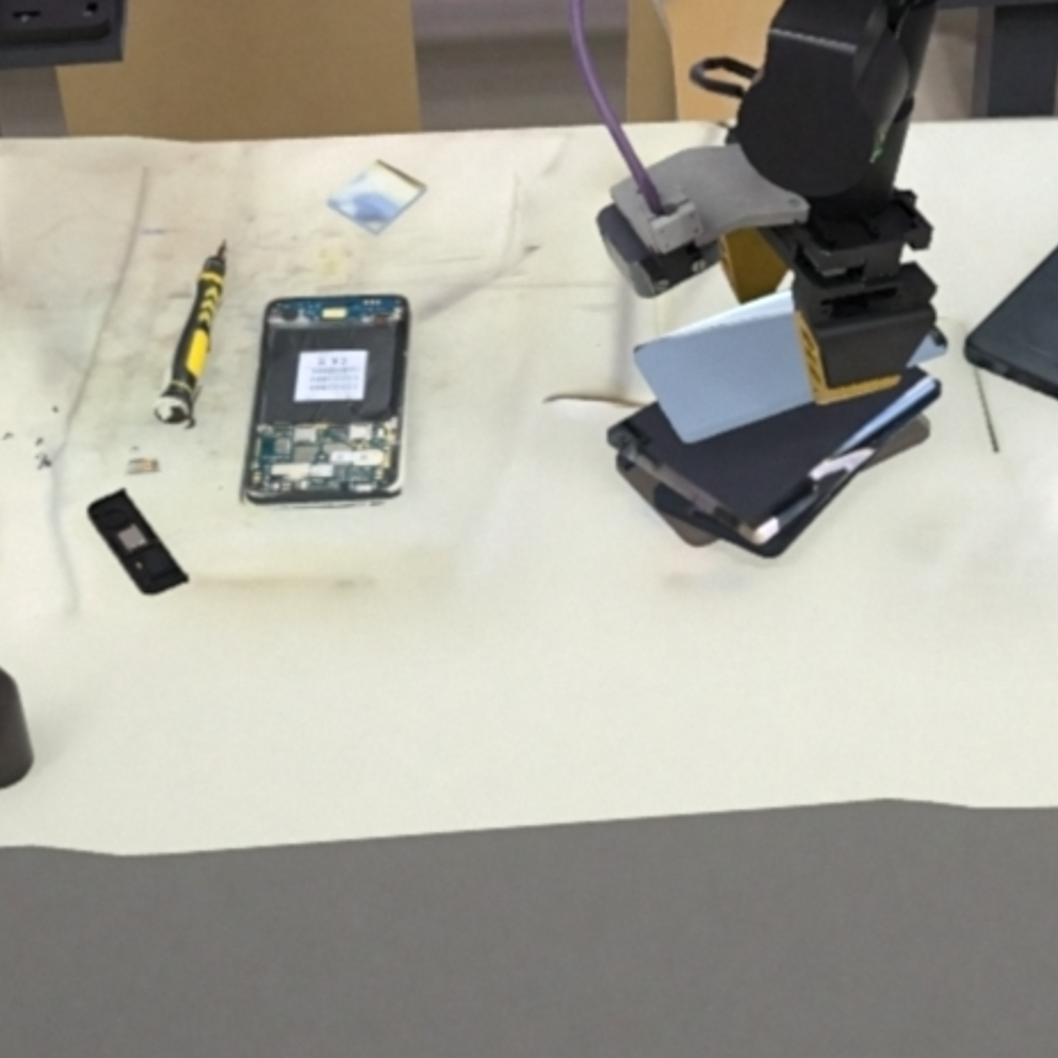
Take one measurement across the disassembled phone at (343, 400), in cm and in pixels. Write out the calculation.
Real size: about 7.2 cm
Edges: (253, 398), (407, 402)
Apparent size = sqrt((407 - 253)^2 + (402 - 398)^2) = 154 px
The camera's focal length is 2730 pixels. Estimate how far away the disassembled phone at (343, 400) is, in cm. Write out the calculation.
Distance = focal length * real size / apparent size = 2730 * 7.2 / 154 = 127.6 cm
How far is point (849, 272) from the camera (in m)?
1.160
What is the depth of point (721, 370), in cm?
122.2
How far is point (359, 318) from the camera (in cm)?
131.7
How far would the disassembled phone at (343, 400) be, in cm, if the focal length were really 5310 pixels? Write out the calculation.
Distance = focal length * real size / apparent size = 5310 * 7.2 / 154 = 248.3 cm
